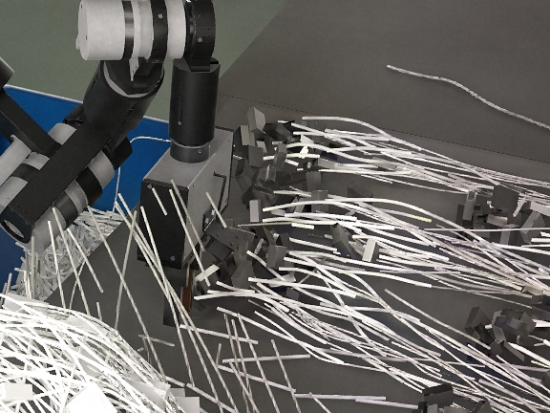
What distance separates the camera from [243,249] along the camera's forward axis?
225.9 cm

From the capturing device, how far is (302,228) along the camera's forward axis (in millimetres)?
2403

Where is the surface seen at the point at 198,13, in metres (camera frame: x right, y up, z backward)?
(-0.069, 0.172, -1.865)

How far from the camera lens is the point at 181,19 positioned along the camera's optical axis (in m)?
1.860

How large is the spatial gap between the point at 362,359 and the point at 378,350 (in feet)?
0.247

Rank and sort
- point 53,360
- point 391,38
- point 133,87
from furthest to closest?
point 391,38, point 133,87, point 53,360

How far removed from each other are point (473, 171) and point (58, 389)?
1.249 m

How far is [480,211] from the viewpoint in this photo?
94.12 inches

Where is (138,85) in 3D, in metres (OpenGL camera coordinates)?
(-0.127, 0.113, -1.956)

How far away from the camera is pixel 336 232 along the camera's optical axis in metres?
2.303

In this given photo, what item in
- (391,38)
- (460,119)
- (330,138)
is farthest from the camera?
(391,38)

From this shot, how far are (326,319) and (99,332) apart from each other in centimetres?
86.2

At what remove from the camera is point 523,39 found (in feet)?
9.710

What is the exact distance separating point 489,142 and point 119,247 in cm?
56.3

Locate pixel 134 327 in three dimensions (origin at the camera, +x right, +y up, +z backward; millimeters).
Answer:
(-147, -126, -2177)

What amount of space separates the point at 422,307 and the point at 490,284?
0.331 ft

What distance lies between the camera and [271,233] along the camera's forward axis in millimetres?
2313

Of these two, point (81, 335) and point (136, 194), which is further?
point (136, 194)

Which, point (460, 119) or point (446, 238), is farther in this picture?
point (460, 119)

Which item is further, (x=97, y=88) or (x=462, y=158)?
(x=462, y=158)

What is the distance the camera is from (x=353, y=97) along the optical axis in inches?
107.64

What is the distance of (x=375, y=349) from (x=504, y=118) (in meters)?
0.710

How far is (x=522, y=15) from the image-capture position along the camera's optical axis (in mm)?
3039
